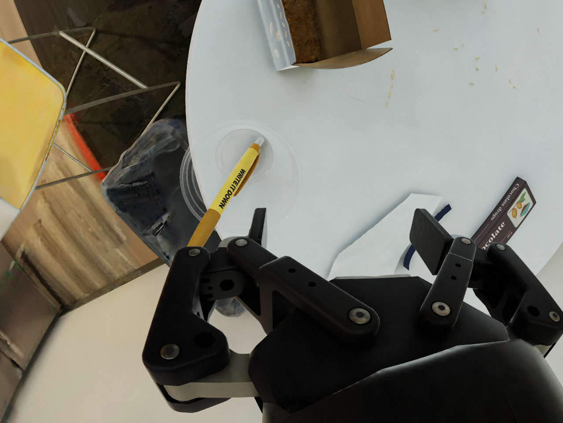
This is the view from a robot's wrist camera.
**Please tell me the depth of the dark flat package at pixel (494,228) as seen from the camera.
1. 32.5 centimetres
2. 14.4 centimetres
3. 21.6 centimetres**
1

**Give me the depth of the spot at pixel (422,53).
1. 47.4 centimetres
2. 12.0 centimetres
3. 23.8 centimetres**
3

**Please report the distance between the lens and the seat at pixel (28,129).
1. 45.9 centimetres
2. 76.5 centimetres**
1

**I wonder if the yellow pen at pixel (243,166) is further away from the camera than the spot at pixel (66,46).
1. No
2. Yes**
1

**What's the range from the camera to the spot at pixel (360,4)?
1. 10.4 centimetres
2. 4.7 centimetres
3. 7.0 centimetres
4. 15.6 centimetres**
1

**Using depth, how far is the yellow pen at pixel (243,166) from the seat at pixel (28,129)?
1. 61.9 centimetres
2. 39.4 centimetres**
1

